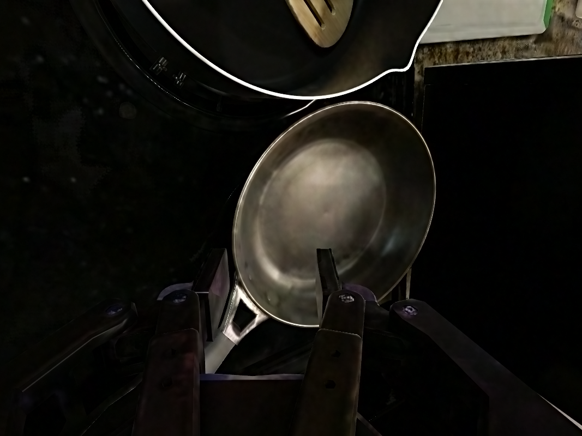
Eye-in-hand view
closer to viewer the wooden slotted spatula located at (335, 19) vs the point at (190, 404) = point at (190, 404)
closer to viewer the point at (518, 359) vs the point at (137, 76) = point at (137, 76)
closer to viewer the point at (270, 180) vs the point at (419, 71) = point at (270, 180)
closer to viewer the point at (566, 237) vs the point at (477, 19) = point at (566, 237)
